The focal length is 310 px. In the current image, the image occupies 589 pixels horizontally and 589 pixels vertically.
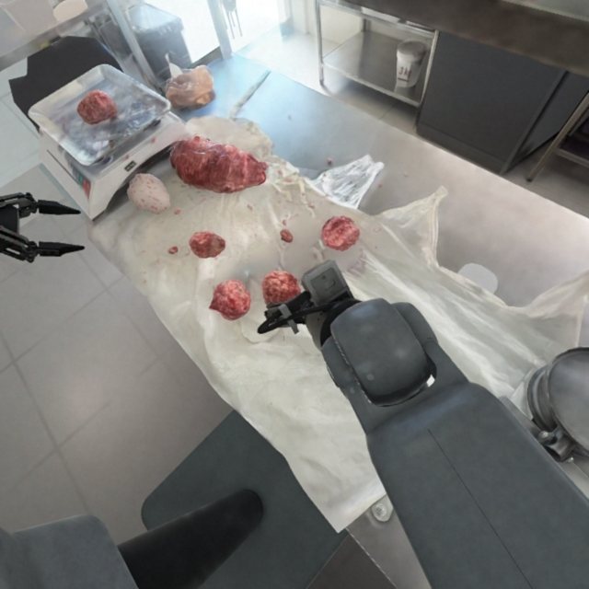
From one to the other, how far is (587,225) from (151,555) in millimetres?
966

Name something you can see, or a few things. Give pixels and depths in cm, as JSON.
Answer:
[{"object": "crumpled orange bag", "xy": [183, 88], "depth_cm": 91.6}, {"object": "meat chunk", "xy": [200, 245], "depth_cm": 66.3}, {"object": "raw red meat portion", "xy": [96, 109], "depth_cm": 73.7}, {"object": "weighing pan", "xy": [129, 103], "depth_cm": 78.6}]

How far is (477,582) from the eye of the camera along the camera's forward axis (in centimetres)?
15.1

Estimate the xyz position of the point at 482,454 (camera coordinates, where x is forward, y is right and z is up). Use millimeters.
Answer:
(180, 111, -94)

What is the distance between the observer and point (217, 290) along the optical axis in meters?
0.587

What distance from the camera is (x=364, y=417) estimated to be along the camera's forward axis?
0.236 meters

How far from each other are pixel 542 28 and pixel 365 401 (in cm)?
32.3

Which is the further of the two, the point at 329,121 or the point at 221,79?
the point at 221,79

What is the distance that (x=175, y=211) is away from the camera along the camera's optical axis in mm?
757

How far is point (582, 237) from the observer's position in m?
0.598

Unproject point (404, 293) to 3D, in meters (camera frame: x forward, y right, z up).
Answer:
(0.585, 0.210, 0.003)

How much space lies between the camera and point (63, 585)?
309 mm

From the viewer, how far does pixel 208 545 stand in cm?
60.5

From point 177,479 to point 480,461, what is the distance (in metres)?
1.214

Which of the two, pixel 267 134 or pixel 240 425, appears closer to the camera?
pixel 267 134

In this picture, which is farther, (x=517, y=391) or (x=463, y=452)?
(x=517, y=391)

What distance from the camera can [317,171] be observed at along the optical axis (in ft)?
2.497

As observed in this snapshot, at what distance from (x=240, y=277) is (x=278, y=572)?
3.140 feet
